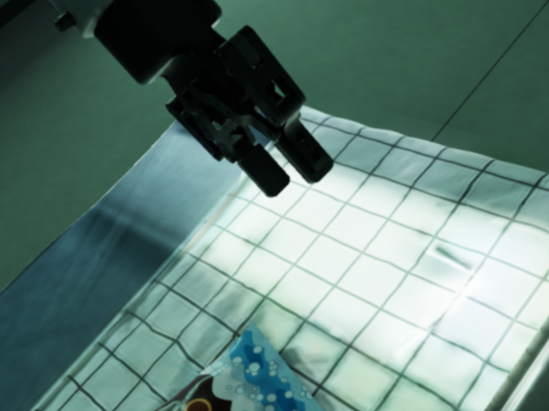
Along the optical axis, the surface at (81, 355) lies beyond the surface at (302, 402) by 5.2 inches.
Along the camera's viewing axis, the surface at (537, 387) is 16.5 inches out.
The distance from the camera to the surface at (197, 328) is 23.0 inches.
